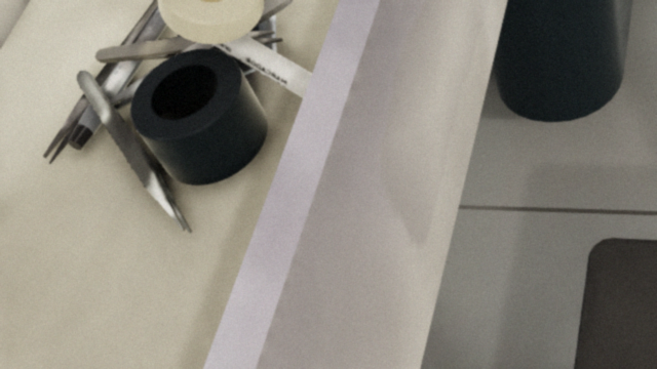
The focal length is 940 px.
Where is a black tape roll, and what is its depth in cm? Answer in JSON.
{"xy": [203, 133], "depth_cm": 40.2}
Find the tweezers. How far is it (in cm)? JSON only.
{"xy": [132, 144], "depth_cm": 44.1}
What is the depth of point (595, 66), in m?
1.375
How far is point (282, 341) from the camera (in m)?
0.258
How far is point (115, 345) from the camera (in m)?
0.391
